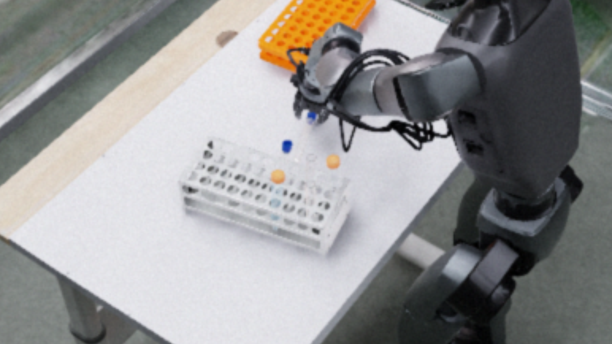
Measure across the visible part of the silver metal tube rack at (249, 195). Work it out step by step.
Physical size ≈ 25.7 cm
Opposite edges: (185, 167), (343, 221)
Size in pixels = √((343 - 185)² + (221 - 167)²) = 167 px
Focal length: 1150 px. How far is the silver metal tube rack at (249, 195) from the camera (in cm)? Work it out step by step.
Distance = focal length · physical size / size in pixels = 1150 · 25.7 / 167 = 177.0 cm
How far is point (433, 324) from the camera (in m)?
1.793
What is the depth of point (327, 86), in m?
1.595
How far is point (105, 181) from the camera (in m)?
1.843
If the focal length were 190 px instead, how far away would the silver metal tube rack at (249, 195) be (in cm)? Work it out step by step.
Distance = focal length · physical size / size in pixels = 190 · 25.7 / 167 = 29.2 cm
